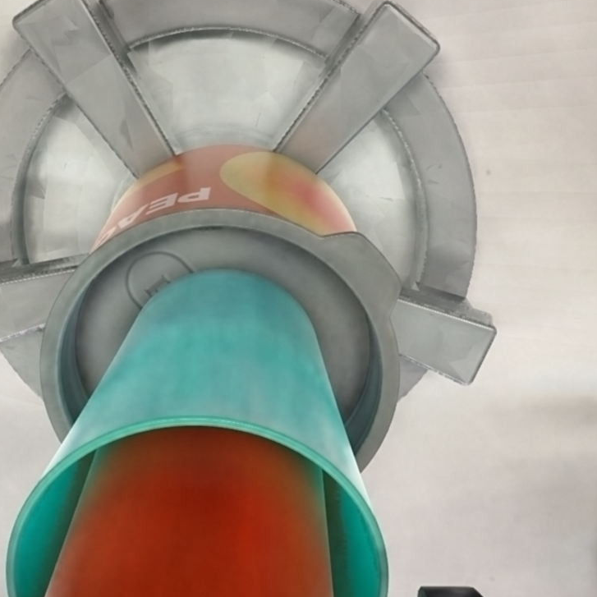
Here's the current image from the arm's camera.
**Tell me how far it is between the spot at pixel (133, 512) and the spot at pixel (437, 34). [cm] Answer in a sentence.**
It's about 16.2 centimeters.

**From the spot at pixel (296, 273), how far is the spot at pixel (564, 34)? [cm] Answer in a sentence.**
It comes to 10.5 centimeters.

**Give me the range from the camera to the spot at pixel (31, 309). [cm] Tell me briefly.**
Roughly 22.2 centimeters.

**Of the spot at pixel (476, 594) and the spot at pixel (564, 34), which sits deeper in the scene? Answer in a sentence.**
The spot at pixel (564, 34) is the more distant one.

